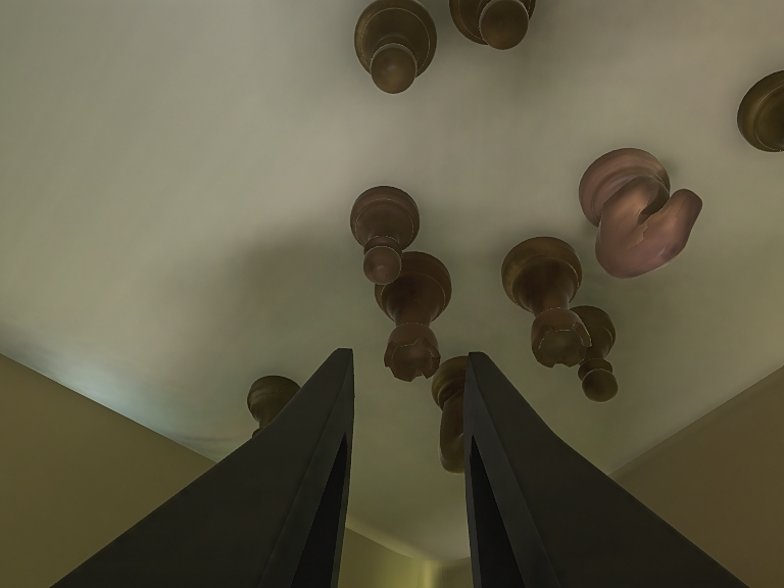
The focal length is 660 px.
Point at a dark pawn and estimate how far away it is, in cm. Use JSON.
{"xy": [389, 43], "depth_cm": 9.3}
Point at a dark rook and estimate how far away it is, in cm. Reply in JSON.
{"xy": [420, 308], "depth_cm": 12.1}
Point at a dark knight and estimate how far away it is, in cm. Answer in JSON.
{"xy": [626, 222], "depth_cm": 10.7}
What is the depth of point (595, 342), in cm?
13.1
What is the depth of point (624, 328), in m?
0.139
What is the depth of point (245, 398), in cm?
15.5
